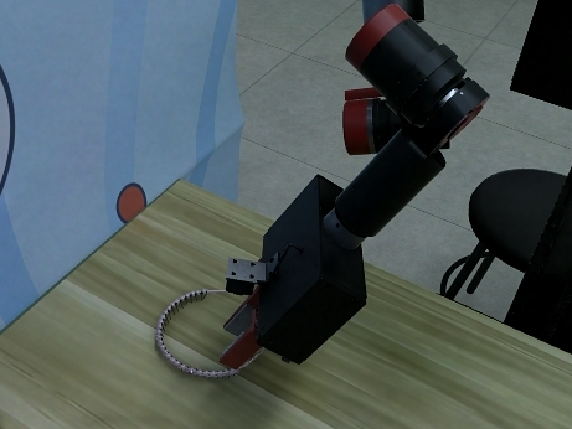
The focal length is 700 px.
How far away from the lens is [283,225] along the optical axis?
2.093ft

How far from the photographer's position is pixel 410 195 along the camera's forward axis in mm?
533

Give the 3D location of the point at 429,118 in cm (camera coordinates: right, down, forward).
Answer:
(10.3, -6.9, 51.0)

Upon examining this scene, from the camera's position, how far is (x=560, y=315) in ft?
3.746

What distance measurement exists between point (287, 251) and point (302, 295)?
0.173ft

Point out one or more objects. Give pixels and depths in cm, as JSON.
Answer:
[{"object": "pink beaded headband", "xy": [214, 373], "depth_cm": 75.2}]

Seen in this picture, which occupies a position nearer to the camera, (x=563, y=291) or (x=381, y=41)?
(x=381, y=41)

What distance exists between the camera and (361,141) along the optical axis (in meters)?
0.784

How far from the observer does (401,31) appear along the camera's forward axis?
1.635ft

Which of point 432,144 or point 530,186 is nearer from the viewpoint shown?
point 432,144

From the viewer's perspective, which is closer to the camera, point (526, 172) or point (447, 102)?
point (447, 102)

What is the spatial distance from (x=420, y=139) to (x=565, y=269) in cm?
71.5

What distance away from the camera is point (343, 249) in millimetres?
563

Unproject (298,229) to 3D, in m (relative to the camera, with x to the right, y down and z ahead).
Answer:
(0.011, 0.013, 0.601)

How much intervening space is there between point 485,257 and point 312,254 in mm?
1300

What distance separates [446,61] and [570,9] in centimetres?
20.9

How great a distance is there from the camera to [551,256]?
3.685ft

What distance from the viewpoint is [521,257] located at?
4.484 ft
